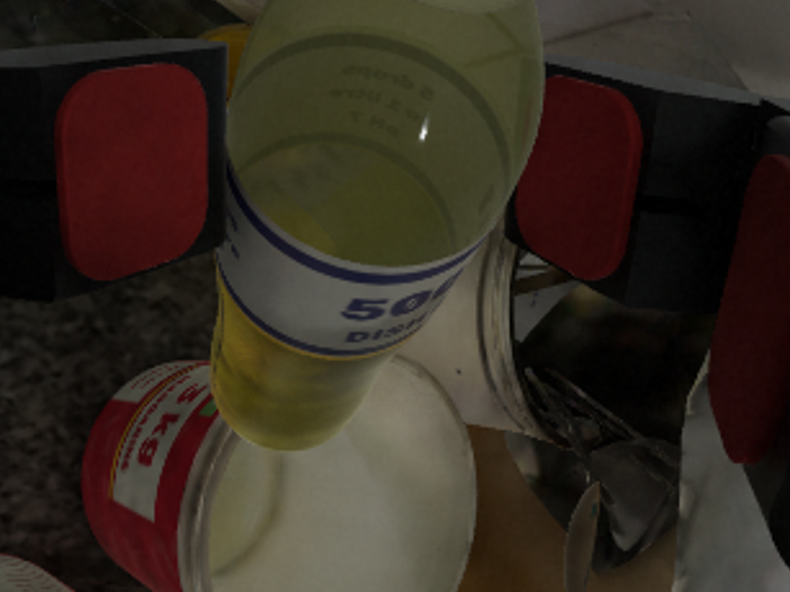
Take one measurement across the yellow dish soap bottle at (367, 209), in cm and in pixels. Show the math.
Real size ≈ 4.8 cm
Opposite edges: (226, 156), (475, 250)
Apparent size = √((475 - 226)² + (250 - 156)²) = 266 px
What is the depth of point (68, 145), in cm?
10.8
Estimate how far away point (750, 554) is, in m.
0.177
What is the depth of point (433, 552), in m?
0.425
